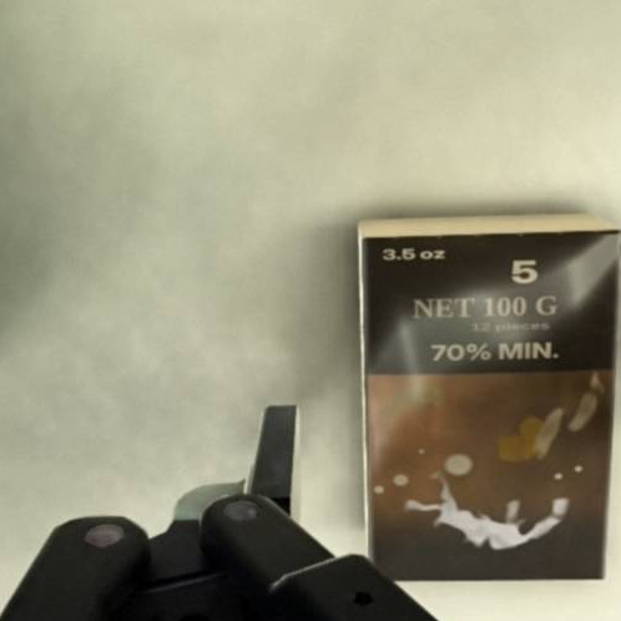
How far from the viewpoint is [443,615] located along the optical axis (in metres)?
0.20

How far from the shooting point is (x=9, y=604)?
0.328 feet

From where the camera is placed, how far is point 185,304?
0.605 feet

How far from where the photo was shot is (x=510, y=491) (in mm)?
171

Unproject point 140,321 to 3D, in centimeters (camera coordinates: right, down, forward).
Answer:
(-3.8, 0.2, 18.6)

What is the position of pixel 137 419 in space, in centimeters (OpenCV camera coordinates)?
(-4.0, 2.5, 19.2)

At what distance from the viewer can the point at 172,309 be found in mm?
185

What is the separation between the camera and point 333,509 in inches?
7.76

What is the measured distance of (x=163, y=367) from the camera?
0.619 feet

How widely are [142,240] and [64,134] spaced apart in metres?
0.03

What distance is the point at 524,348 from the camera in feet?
0.53

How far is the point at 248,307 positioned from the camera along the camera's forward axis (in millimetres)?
184

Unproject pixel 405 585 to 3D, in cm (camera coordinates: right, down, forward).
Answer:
(2.3, 6.5, 20.2)
